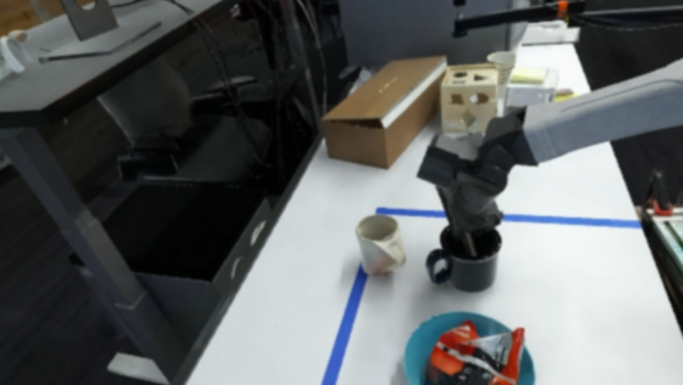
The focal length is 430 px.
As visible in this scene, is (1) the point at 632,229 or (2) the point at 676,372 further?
(1) the point at 632,229

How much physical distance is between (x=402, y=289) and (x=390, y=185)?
1.117 feet

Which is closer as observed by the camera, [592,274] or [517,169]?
[592,274]

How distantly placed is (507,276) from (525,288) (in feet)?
0.119

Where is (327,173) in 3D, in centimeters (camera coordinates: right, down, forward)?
(-4.2, -5.1, 118.4)

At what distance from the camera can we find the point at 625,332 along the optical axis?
2.260 feet

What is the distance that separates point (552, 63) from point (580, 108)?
113.2 centimetres

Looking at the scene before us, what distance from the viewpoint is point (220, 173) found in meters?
1.610

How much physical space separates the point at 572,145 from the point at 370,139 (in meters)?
0.627

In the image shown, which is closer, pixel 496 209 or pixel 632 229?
pixel 496 209

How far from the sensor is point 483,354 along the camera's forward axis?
1.863 ft

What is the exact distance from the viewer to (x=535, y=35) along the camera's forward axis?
1711 mm

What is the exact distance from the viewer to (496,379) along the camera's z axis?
0.544 meters

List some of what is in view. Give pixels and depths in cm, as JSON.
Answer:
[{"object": "cardboard box", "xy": [375, 123], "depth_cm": 135.6}, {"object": "beige cup", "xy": [382, 256], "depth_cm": 81.4}, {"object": "wooden shape sorter box", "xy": [452, 113], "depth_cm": 121.2}, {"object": "snack bag", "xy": [456, 367], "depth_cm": 58.5}]

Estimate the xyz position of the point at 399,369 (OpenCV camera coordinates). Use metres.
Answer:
(0.090, 0.286, 0.692)

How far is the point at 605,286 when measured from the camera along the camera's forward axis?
0.761m

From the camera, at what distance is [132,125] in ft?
5.695

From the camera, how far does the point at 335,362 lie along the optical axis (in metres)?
0.719
